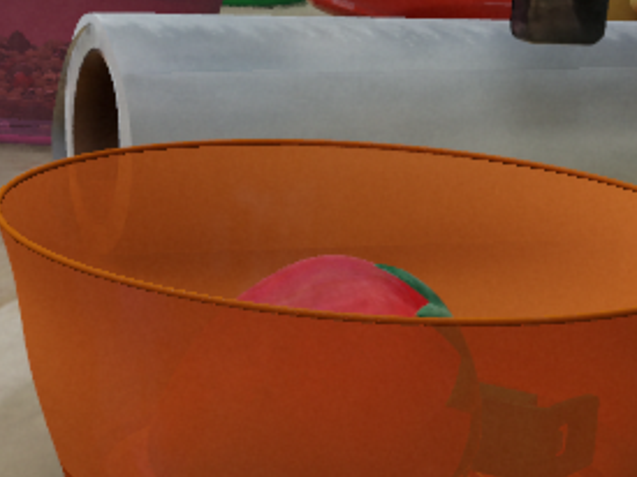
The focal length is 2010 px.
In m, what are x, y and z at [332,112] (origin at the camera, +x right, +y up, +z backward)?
(0.003, 0.029, -0.468)

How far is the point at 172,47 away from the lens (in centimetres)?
46.5

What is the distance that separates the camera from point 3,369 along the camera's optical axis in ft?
1.280

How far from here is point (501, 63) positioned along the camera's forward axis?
19.31 inches

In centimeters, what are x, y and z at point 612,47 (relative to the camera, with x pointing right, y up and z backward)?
(7.3, 4.7, -50.5)

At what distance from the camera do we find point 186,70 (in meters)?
0.461

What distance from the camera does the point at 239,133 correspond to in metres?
0.459

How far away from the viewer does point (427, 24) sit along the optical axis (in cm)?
49.8

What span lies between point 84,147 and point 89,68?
0.021 m

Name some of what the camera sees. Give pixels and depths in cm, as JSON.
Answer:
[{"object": "orange bowl", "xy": [610, 297], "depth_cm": 35.9}]

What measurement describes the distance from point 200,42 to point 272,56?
0.017m

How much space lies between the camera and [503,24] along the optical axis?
1.659 ft

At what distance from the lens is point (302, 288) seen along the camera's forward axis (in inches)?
11.47
